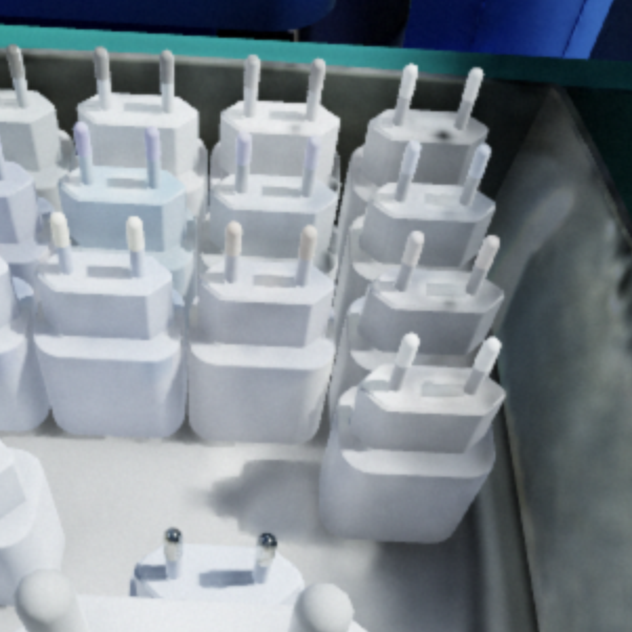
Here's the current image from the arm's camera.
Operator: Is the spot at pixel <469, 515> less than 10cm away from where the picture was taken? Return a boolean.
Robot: false
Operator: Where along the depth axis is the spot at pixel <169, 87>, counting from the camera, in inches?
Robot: Maybe 10.1in.
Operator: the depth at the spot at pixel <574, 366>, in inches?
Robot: Close to 10.0in.
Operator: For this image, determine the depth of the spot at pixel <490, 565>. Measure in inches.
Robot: Around 9.8in.
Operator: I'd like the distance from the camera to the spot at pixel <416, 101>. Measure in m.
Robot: Around 0.285m.
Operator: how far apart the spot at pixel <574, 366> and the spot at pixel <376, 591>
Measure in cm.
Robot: roughly 8.5cm
